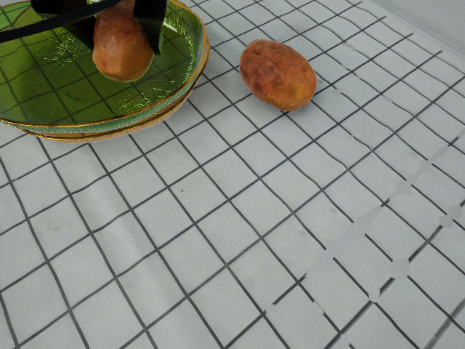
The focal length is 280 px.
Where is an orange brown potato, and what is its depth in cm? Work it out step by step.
Location: (277, 67)
Edge pixels: (240, 56), (314, 93)
Size in the image = sqrt((314 - 240)^2 + (93 - 56)^2) = 83 px
Physical size: about 8.9 cm
Depth = focal length * physical size / size in the image = 280 * 8.9 / 83 = 30.0 cm
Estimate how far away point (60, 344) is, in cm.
20.8
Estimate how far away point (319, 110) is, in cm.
32.9
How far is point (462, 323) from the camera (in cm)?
22.3
